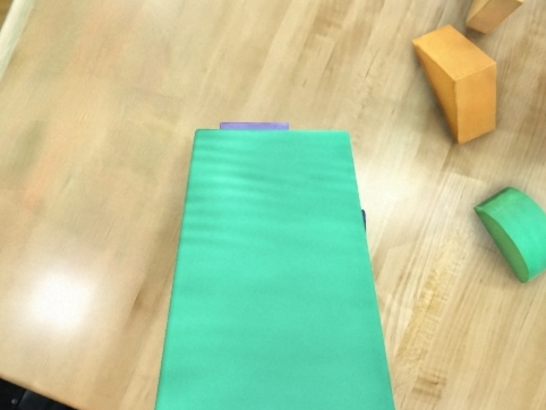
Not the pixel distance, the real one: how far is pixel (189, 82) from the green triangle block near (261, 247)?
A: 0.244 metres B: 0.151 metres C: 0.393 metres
C
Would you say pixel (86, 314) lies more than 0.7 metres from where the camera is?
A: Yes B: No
B
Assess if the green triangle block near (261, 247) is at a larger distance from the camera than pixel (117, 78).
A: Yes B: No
B
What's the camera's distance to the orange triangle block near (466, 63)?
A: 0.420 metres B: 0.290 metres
A
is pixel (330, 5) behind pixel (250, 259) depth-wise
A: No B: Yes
B
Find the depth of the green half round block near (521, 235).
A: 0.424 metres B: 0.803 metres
A
